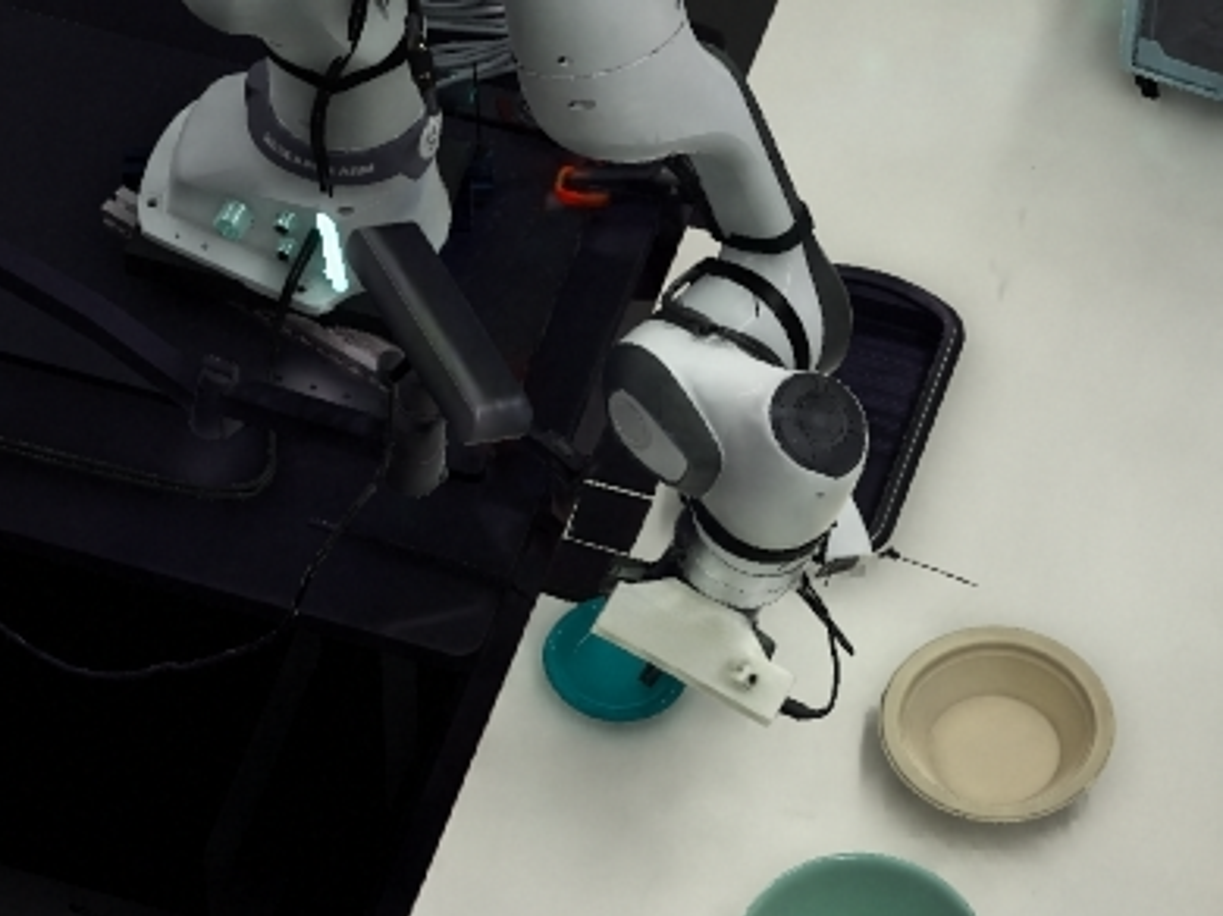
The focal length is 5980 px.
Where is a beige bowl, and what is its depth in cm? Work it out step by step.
Position in the image: (1005, 688)
Edges: (878, 723), (1115, 723)
Size in pixels = 1115 - 878 = 237 px
Physical size ≈ 15.9 cm
Distance from the camera = focal length · physical size / size in pixels = 5980 · 15.9 / 237 = 401.2 cm
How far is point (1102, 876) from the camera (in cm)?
399.1
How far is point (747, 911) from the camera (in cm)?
387.8
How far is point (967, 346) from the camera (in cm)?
424.6
